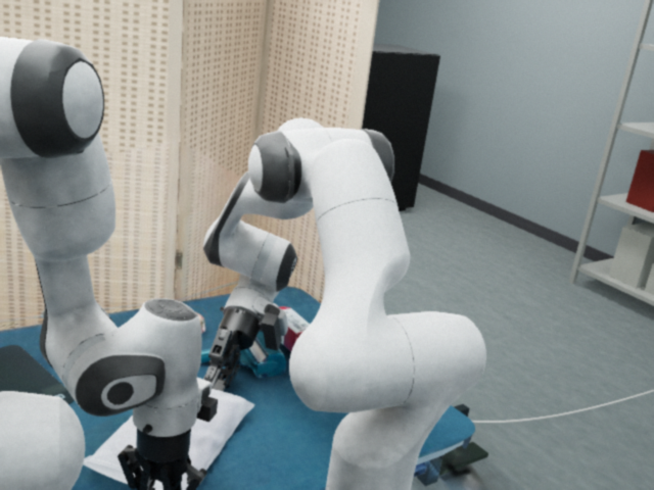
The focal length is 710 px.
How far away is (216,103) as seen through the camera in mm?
1743

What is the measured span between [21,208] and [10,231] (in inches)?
38.00

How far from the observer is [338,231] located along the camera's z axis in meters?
0.88

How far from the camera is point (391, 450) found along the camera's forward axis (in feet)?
2.84

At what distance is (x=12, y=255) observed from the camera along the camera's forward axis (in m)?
1.64

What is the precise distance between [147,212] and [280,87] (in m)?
0.54

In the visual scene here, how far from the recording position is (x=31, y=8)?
144.7 centimetres

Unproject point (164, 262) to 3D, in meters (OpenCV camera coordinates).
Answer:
(-0.389, 0.043, 1.686)

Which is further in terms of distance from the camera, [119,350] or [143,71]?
[143,71]

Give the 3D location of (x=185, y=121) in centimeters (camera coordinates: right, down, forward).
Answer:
(-31.9, -27.7, 159.2)

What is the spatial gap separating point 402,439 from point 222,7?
3.868 ft

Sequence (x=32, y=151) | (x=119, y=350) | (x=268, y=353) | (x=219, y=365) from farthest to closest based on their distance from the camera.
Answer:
1. (x=268, y=353)
2. (x=219, y=365)
3. (x=119, y=350)
4. (x=32, y=151)

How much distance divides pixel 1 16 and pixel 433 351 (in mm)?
1164

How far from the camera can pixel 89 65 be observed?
0.64 meters

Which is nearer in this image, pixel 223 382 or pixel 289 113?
pixel 223 382

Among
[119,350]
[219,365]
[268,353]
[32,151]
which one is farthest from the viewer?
[268,353]

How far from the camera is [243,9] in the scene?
5.869ft

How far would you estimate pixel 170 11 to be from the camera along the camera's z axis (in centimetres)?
147.3

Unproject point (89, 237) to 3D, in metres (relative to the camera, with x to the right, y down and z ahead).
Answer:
(-0.259, -0.008, 0.770)

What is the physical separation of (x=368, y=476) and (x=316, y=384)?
16.3cm

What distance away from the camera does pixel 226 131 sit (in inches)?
72.48

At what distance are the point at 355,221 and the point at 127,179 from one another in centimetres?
88.4

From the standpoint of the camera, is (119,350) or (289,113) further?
(289,113)
